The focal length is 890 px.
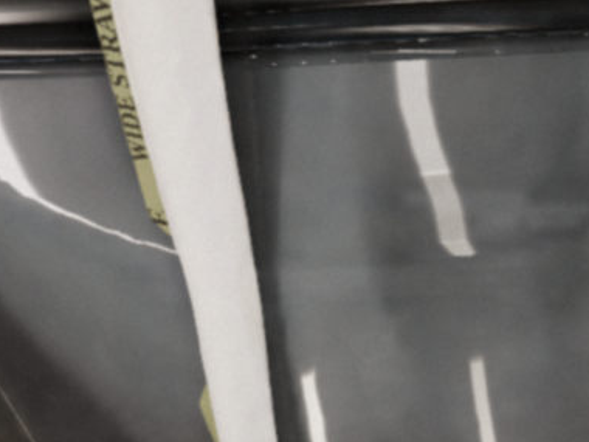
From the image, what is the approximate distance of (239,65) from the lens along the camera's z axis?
0.166m

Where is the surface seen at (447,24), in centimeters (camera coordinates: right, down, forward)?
(2.8, -3.5, 15.9)

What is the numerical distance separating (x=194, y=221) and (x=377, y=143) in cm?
3.8

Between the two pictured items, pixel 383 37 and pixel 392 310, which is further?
pixel 392 310

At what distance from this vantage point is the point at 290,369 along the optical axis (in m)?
0.209

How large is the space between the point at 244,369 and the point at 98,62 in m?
0.072

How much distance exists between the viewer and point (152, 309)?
0.199 metres

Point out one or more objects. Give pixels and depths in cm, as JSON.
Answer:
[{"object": "white paper wrapped straw", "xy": [183, 154], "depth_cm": 15.5}]

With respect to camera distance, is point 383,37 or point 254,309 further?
point 254,309

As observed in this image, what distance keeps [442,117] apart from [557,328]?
0.061 metres

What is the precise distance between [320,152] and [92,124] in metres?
0.044

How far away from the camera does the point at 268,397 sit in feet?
0.662

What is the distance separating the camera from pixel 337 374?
0.687 ft

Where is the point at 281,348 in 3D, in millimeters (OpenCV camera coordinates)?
(-3, 29, 204)

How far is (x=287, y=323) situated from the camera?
198mm

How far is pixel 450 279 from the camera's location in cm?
18.6

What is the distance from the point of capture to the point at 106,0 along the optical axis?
0.149 m
